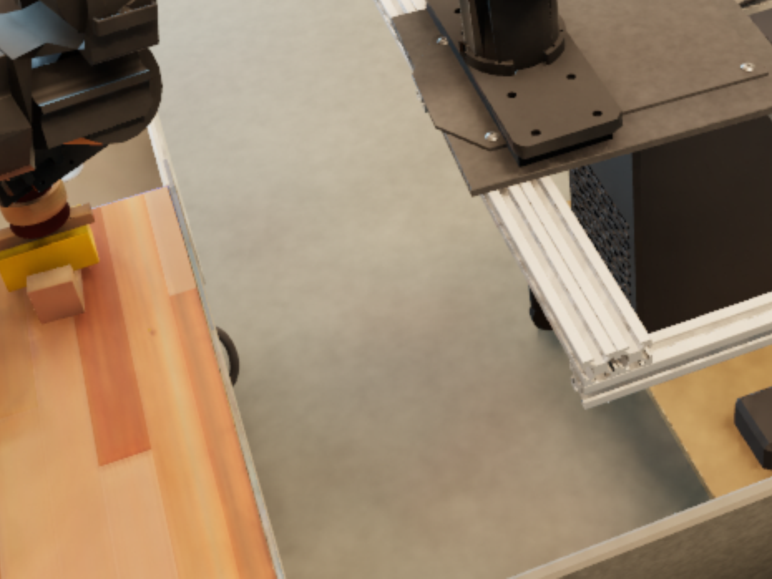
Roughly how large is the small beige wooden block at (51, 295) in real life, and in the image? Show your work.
Actual size ≈ 3.3 cm
Edge pixels: (31, 301), (82, 287)
Apparent size = √((82 - 31)² + (301 - 287)²) = 53 px
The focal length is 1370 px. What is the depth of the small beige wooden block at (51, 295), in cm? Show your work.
Distance from the camera = focal length · actual size / apparent size = 1370 · 3.3 / 53 = 85.3 cm
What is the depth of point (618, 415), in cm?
142.3
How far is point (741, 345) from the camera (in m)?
0.758
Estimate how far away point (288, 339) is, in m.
1.556
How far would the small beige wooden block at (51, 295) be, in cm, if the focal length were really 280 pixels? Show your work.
Distance from the camera = focal length · actual size / apparent size = 280 · 3.3 / 53 = 17.4 cm
